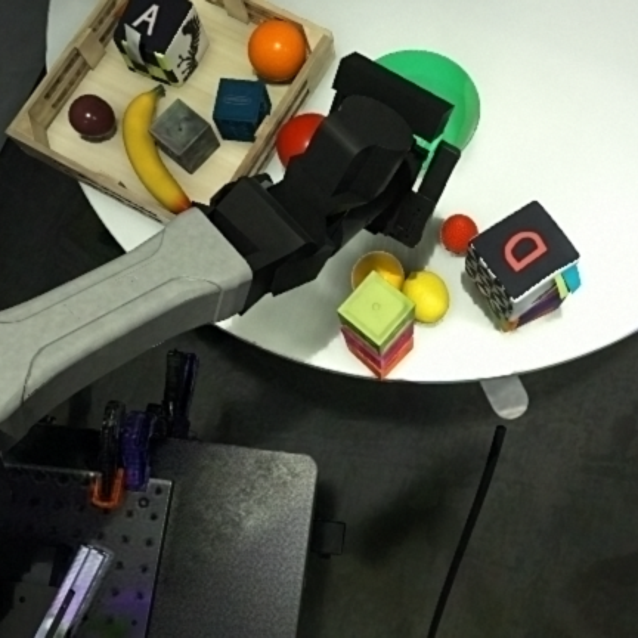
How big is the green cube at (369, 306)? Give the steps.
Actual size: about 6.4 cm
Edge pixels: (353, 291), (400, 333)
Apparent size = sqrt((400 - 353)^2 + (333 - 291)^2) = 63 px
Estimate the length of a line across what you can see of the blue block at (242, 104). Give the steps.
Actual size: about 7.5 cm
Edge pixels: (238, 141), (245, 79)
Apparent size = sqrt((245 - 238)^2 + (141 - 79)^2) = 62 px
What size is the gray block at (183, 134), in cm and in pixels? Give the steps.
Actual size: about 7.5 cm
Edge pixels: (162, 113), (208, 159)
Apparent size = sqrt((208 - 162)^2 + (159 - 113)^2) = 65 px
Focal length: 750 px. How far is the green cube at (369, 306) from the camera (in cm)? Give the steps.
Distance = focal length * actual size / apparent size = 750 * 6.4 / 63 = 76.2 cm
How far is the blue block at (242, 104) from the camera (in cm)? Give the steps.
Distance = focal length * actual size / apparent size = 750 * 7.5 / 62 = 90.7 cm
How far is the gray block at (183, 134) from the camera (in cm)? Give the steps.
Distance = focal length * actual size / apparent size = 750 * 7.5 / 65 = 86.5 cm
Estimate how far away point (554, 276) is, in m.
0.710
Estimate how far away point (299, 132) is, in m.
0.846
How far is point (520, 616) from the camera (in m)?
1.463
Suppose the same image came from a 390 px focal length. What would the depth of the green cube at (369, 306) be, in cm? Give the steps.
Distance = focal length * actual size / apparent size = 390 * 6.4 / 63 = 39.6 cm
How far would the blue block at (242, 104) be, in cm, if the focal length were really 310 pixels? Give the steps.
Distance = focal length * actual size / apparent size = 310 * 7.5 / 62 = 37.5 cm
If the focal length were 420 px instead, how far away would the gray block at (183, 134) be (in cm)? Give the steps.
Distance = focal length * actual size / apparent size = 420 * 7.5 / 65 = 48.5 cm
